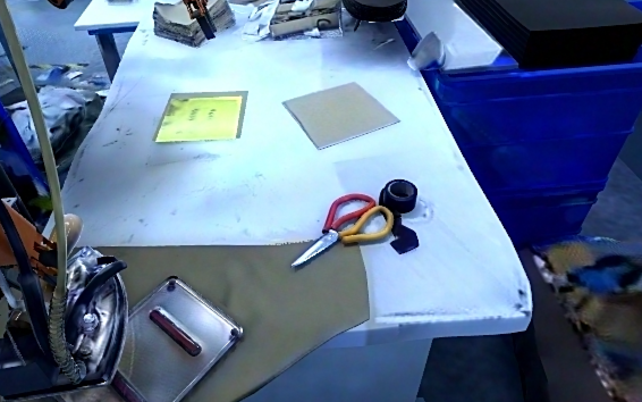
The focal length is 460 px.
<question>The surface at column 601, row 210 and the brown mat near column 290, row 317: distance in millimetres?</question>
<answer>approx. 1673 mm</answer>
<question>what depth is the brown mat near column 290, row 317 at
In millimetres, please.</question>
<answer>approx. 671 mm</answer>
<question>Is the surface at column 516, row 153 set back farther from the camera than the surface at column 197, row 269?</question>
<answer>yes</answer>
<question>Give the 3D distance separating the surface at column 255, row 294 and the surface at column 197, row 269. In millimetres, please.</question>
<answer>approx. 106 mm</answer>
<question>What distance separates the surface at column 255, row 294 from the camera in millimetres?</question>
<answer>approx. 696 mm</answer>
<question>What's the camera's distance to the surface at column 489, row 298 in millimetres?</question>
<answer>approx. 700 mm</answer>
